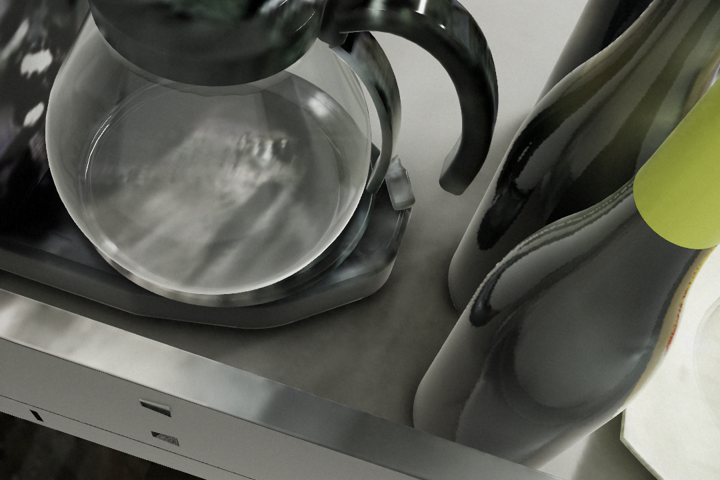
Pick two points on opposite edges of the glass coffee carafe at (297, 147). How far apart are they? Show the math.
Actual span ≈ 19.6 cm
Edges: (46, 147), (490, 147)
Span in pixels = 490 - 46 = 444 px
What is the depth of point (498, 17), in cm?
58.7
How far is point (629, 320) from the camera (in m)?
0.254
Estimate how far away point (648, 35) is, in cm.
28.1
